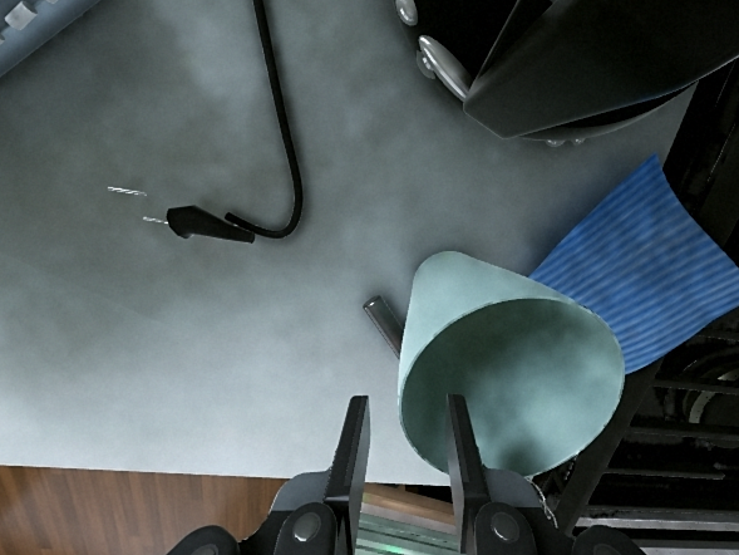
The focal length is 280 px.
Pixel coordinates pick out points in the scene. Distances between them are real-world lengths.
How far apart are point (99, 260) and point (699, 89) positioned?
465 mm

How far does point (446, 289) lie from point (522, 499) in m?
0.07

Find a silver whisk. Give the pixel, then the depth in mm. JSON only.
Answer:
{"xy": [388, 322], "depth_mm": 218}

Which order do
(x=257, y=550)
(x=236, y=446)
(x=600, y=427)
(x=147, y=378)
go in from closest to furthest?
(x=257, y=550) → (x=600, y=427) → (x=147, y=378) → (x=236, y=446)

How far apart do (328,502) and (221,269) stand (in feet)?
0.65

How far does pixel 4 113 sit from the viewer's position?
21.1 cm

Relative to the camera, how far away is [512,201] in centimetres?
19.7

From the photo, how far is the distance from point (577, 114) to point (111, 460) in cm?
43.0

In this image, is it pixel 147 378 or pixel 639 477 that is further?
pixel 639 477

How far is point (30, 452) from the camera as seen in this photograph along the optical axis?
0.31 m

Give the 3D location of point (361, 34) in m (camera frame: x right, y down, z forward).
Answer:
(0.000, -0.148, 0.175)

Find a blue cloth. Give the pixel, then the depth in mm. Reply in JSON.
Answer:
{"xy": [646, 261], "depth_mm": 175}

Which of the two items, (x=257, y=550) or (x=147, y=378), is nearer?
(x=257, y=550)

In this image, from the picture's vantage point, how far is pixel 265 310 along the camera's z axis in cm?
24.3

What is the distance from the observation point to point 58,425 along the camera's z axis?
0.29 meters

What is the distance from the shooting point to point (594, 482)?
24.1 centimetres

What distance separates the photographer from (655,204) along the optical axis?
0.17 metres

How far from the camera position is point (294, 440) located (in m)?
0.29

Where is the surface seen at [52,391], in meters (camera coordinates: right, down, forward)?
(-0.254, 0.094, 0.283)
